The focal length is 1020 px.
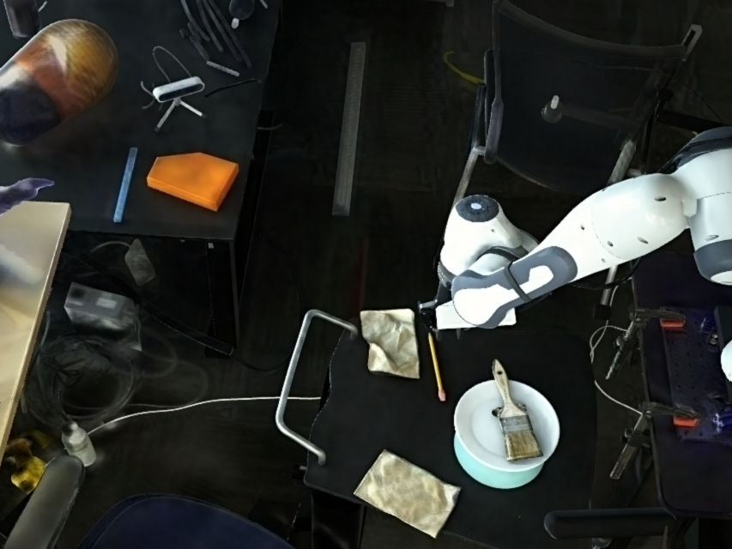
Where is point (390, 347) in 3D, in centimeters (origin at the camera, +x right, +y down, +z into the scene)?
(5.0, 14.7, 203.5)

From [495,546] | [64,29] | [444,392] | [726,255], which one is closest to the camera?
[726,255]

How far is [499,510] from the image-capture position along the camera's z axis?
182.8cm

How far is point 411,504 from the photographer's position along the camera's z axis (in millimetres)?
1822

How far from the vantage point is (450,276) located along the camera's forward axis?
173.4 cm

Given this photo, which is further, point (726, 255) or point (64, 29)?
point (64, 29)

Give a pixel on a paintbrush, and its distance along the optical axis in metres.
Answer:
[513, 425], 1.837 metres

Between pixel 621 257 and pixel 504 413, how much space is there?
20.18 inches

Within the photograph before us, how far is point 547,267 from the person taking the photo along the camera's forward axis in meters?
1.48

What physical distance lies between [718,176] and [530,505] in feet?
2.48

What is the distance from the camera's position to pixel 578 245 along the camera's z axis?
1.45 metres

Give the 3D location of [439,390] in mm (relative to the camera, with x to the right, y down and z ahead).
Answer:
(143, 225, 1970)

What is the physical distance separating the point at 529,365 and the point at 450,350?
16.2 centimetres

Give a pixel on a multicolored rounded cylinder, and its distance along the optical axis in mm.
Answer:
(57, 87), 2499 mm

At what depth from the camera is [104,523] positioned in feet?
6.63

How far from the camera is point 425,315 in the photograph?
1.84m

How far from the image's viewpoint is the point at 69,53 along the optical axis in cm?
250.6

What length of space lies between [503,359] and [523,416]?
208 millimetres

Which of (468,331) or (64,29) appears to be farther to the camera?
(64,29)

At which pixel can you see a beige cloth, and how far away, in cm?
(398, 347), 203.4 cm
